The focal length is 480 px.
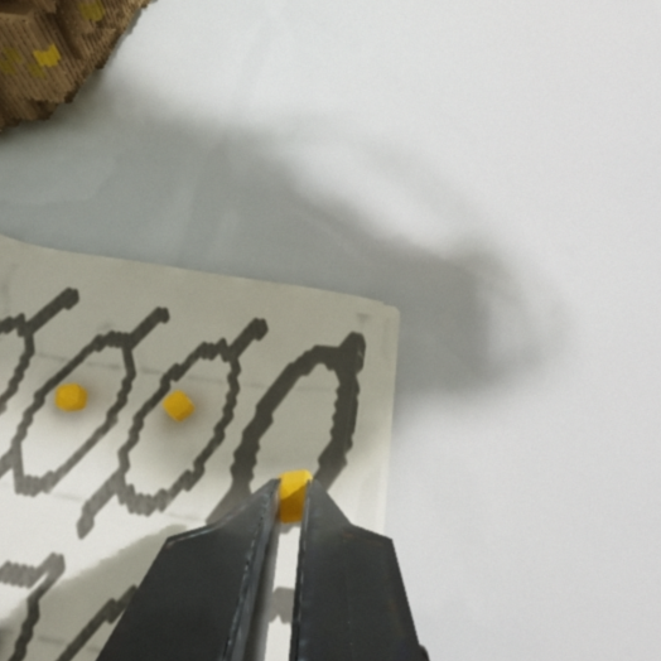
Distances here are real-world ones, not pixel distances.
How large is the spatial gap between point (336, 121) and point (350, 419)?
141mm

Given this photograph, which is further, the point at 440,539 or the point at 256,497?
the point at 440,539

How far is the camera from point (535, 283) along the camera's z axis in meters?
0.190

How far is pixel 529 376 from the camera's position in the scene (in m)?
0.175

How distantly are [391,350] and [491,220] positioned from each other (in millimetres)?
74

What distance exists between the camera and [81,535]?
150 millimetres

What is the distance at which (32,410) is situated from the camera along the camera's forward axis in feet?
0.540

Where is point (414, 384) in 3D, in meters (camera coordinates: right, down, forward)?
(0.030, 0.019, 0.173)

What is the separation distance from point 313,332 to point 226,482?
59 millimetres

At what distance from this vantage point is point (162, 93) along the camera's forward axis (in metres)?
0.230

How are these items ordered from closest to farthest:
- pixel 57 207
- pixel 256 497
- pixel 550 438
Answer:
pixel 256 497, pixel 550 438, pixel 57 207

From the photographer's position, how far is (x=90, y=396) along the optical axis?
167mm

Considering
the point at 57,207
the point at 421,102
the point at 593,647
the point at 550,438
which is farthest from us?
the point at 421,102

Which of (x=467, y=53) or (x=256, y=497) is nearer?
(x=256, y=497)

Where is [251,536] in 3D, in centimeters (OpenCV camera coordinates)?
(-1.0, 2.7, 6.4)

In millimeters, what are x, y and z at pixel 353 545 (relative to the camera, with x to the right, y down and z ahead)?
(3, 27, 62)

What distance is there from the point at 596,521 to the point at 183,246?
0.175m

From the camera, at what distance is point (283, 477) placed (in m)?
0.098

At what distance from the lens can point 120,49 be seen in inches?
9.53

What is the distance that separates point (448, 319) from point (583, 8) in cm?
21.0

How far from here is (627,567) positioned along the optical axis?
0.151 meters

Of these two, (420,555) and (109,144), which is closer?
(420,555)

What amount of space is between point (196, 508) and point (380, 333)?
85 millimetres
